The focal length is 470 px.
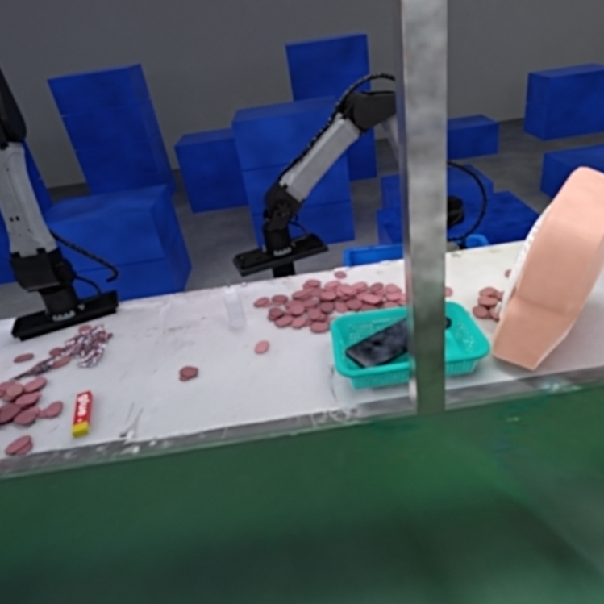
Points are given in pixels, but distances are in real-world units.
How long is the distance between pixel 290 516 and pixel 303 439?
0.11m

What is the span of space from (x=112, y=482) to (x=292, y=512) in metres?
0.24

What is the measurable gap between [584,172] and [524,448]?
1.241ft

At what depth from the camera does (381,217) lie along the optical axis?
2.23 meters

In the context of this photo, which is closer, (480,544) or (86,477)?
(480,544)

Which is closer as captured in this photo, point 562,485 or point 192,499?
point 562,485

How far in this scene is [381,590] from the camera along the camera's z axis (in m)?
0.46

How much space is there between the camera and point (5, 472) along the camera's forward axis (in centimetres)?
66.8

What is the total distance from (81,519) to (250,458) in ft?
0.67

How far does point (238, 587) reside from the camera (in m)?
0.48

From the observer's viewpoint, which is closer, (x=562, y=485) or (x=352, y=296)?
(x=562, y=485)

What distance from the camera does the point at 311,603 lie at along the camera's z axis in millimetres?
459

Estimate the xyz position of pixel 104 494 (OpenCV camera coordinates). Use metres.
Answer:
(-0.243, 0.238, 0.609)

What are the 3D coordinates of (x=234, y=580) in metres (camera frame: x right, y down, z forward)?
(-0.067, 0.280, 0.491)

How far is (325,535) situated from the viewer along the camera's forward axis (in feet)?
1.69

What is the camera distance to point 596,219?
0.53 m

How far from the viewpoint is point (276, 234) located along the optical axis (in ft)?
3.42
